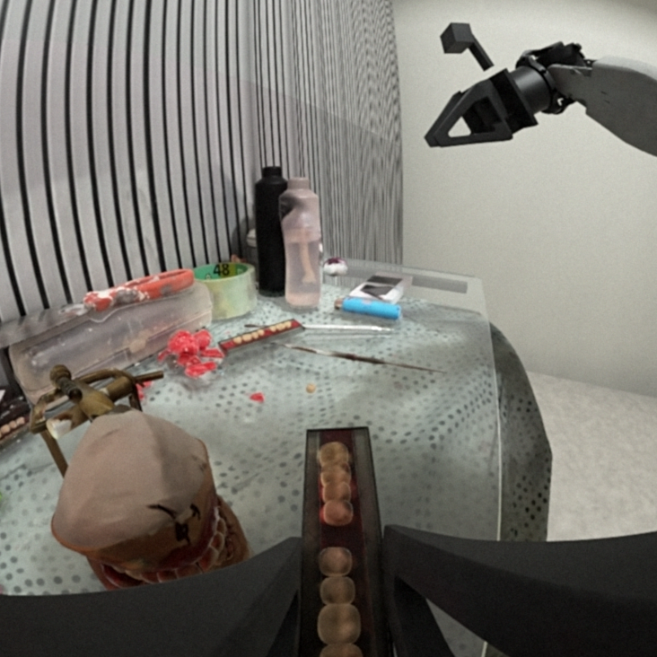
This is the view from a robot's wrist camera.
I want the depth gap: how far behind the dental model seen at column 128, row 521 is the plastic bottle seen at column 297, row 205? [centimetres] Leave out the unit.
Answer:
28.3
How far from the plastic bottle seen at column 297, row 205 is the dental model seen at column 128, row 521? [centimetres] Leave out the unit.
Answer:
34.2
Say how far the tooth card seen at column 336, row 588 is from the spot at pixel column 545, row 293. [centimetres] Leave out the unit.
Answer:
193.5
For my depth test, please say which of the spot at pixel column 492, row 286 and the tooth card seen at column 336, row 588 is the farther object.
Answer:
spot at pixel column 492, row 286
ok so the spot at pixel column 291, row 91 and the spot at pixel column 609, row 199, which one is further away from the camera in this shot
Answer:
spot at pixel column 609, row 199
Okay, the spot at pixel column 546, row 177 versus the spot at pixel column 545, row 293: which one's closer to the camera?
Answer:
spot at pixel column 546, row 177
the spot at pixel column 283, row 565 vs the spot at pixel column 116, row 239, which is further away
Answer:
spot at pixel column 116, row 239
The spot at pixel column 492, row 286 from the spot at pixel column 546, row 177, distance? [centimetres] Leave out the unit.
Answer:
67.2
